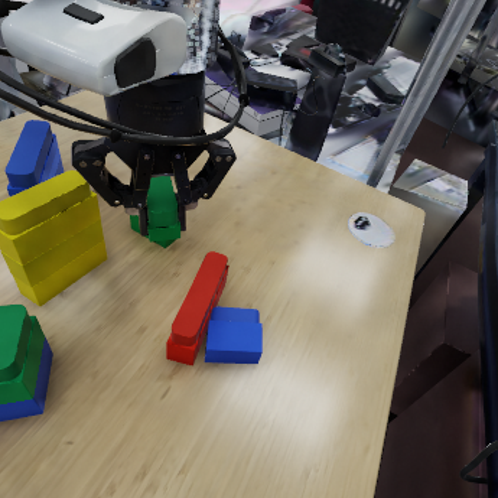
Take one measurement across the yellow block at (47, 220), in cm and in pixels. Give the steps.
Actual span ≈ 6.5 cm
Endpoints: (31, 187), (59, 243)
Apparent span = √((59 − 31)² + (243 − 187)²) = 63 px
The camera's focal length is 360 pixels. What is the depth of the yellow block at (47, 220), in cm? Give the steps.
Depth = focal length × actual span / apparent span = 360 × 6.5 / 63 = 37.1 cm
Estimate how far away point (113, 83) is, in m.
0.196
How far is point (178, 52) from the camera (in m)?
0.225
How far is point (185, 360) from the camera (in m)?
0.407
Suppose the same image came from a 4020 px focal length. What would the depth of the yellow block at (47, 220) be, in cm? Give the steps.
Depth = focal length × actual span / apparent span = 4020 × 6.5 / 63 = 414.8 cm
